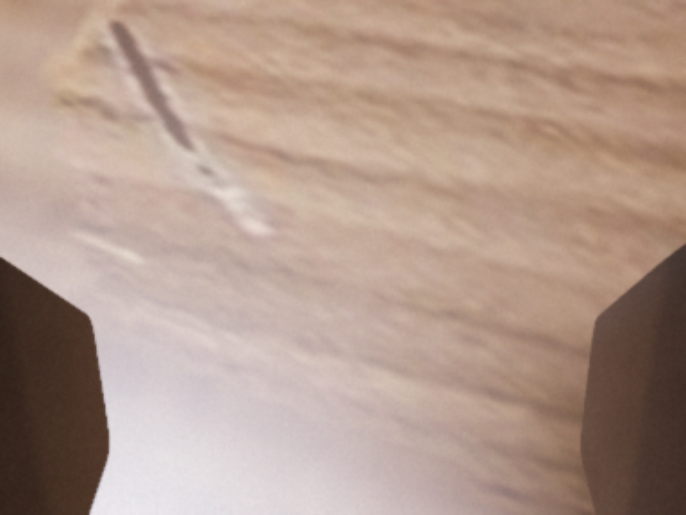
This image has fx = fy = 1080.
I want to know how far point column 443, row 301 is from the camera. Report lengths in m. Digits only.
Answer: 0.137
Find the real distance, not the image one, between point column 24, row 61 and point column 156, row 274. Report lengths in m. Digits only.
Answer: 0.037
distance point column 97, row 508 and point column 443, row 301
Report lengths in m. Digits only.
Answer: 0.051
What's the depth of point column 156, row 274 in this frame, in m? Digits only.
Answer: 0.144
